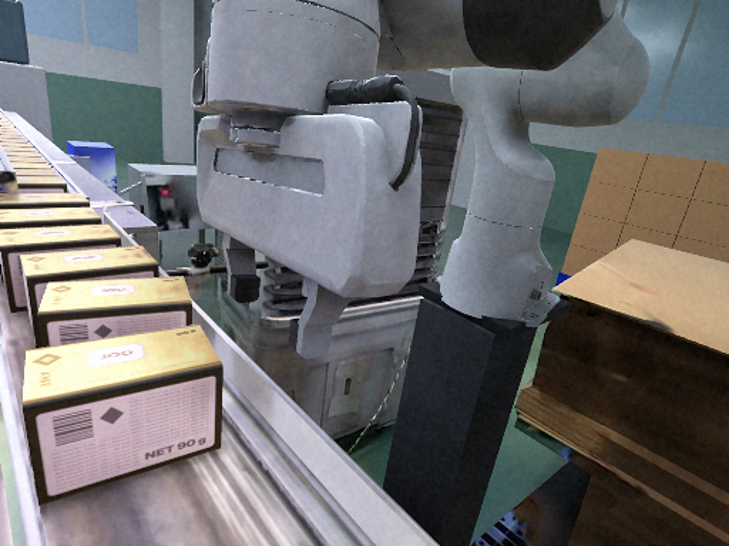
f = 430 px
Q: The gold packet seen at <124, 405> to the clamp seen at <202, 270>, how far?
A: roughly 35.1 centimeters
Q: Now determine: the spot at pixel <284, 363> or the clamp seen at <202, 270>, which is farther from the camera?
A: the spot at pixel <284, 363>
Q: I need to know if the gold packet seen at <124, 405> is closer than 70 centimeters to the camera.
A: yes
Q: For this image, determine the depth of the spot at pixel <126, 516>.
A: roughly 27.9 centimeters
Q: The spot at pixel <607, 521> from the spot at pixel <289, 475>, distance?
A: roughly 84.9 centimeters
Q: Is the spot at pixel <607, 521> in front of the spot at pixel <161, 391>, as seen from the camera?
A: no
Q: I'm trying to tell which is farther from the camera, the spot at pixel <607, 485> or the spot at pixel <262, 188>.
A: the spot at pixel <607, 485>
